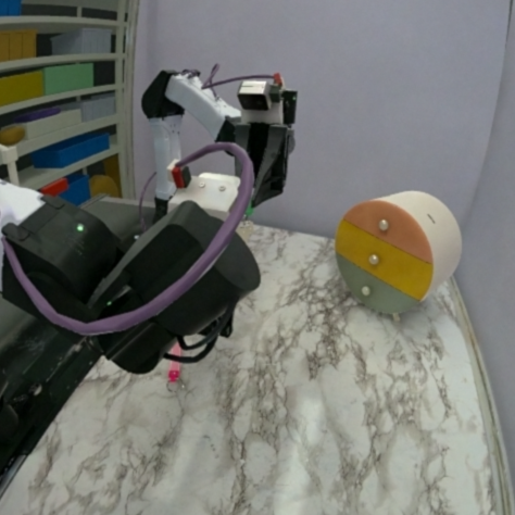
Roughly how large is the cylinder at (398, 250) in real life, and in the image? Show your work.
Real span ≈ 22.9 cm
Opposite edges: (357, 204), (433, 290)
Span in the image = √((433 - 357)² + (290 - 204)²) = 115 px
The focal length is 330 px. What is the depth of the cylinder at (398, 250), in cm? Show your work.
Distance from the camera = focal length × real span / span in the image = 330 × 22.9 / 115 = 65.7 cm
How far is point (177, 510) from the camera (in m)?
0.344
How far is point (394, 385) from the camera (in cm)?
56.1
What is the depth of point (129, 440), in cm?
41.5
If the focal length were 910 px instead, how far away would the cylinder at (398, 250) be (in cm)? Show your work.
Distance from the camera = focal length × real span / span in the image = 910 × 22.9 / 115 = 181.2 cm
